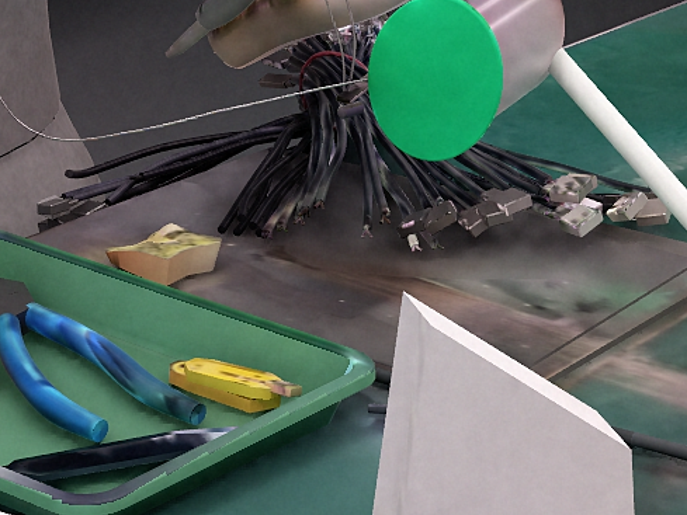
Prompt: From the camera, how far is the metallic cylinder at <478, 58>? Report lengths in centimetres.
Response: 100.3 cm

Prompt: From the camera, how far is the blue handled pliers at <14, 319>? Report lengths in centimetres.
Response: 106.2 cm

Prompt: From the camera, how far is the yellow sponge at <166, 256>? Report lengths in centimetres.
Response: 112.1 cm

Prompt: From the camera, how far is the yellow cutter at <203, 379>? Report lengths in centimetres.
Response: 102.0 cm

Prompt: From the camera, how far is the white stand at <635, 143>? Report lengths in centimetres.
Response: 103.4 cm

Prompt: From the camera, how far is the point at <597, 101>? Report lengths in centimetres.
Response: 104.4 cm

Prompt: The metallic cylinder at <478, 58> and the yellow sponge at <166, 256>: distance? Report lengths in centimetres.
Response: 18.5 cm

